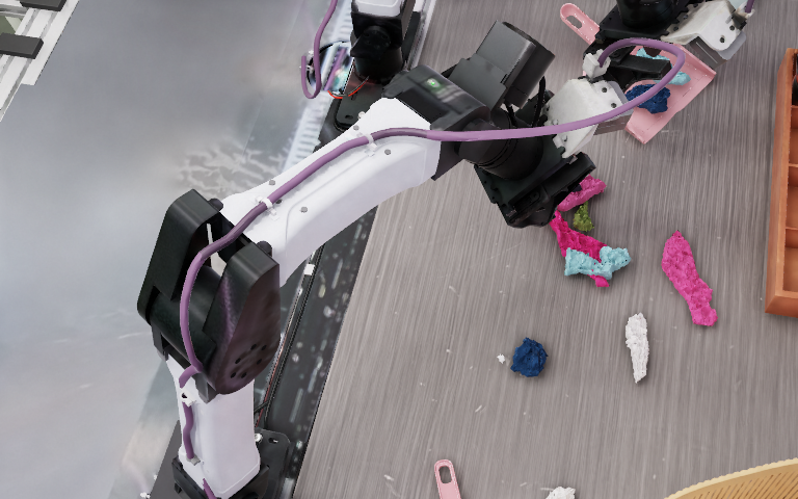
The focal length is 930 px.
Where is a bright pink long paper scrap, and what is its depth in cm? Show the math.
Location: (683, 265)
Edges: (667, 240), (711, 325)
Span in the image = sqrt((711 - 667)^2 + (325 - 240)^2) = 96 px
Real span ≈ 11.3 cm
Distance = focal length * real span / span in the image = 930 * 11.3 / 96 = 109.5 cm
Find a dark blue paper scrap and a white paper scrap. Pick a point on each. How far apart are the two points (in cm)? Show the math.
Dark blue paper scrap: pixel (536, 357), depth ≈ 102.9 cm
White paper scrap: pixel (641, 352), depth ≈ 102.1 cm
Difference in the image plane ≈ 11.5 cm
Depth difference = 102.9 - 102.1 = 0.8 cm
Distance = sqrt(difference in the image plane^2 + depth difference^2) = sqrt(11.5^2 + 0.8^2) = 11.5 cm
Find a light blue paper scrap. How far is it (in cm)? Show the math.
Location: (619, 256)
Edges: (565, 258), (626, 264)
Span in the image = sqrt((626 - 565)^2 + (264 - 258)^2) = 61 px
Real span ≈ 7.0 cm
Distance = focal length * real span / span in the image = 930 * 7.0 / 61 = 106.7 cm
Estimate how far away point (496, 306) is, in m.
1.084
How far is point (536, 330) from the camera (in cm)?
106.5
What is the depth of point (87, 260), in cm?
116.4
